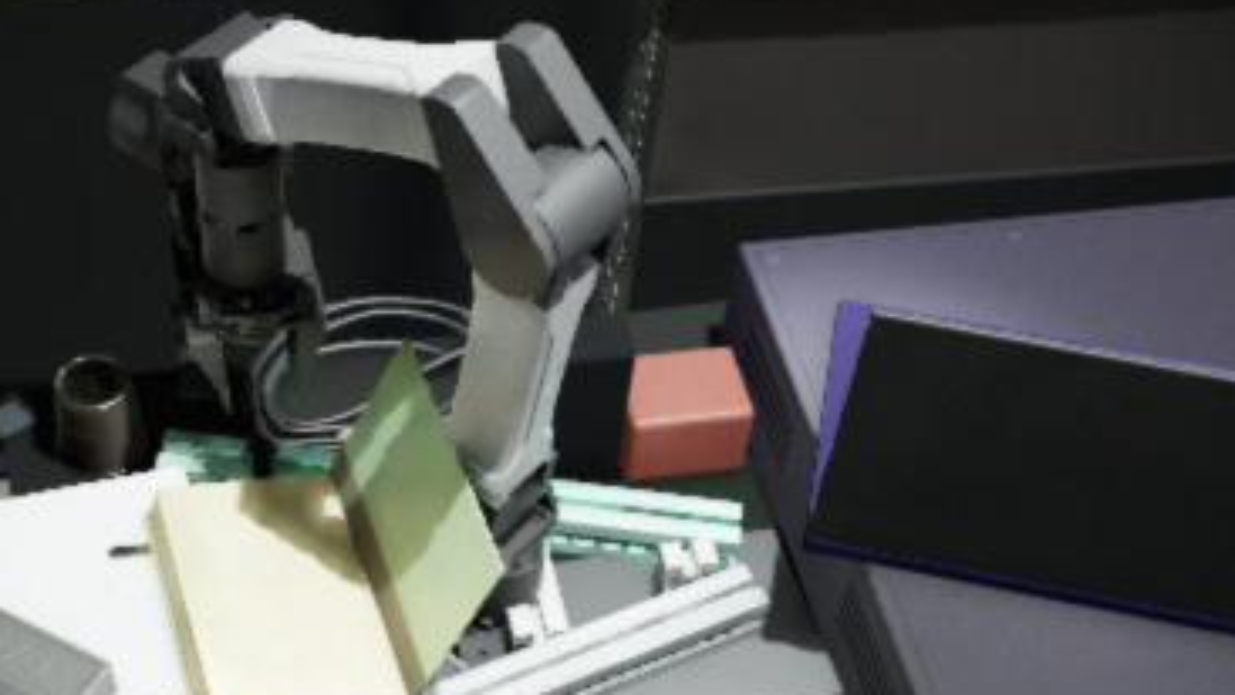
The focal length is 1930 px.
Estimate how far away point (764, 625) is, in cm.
140.0
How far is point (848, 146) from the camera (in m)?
2.47
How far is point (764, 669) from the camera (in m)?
1.38
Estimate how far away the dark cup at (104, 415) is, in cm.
142.5
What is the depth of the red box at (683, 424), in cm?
146.7
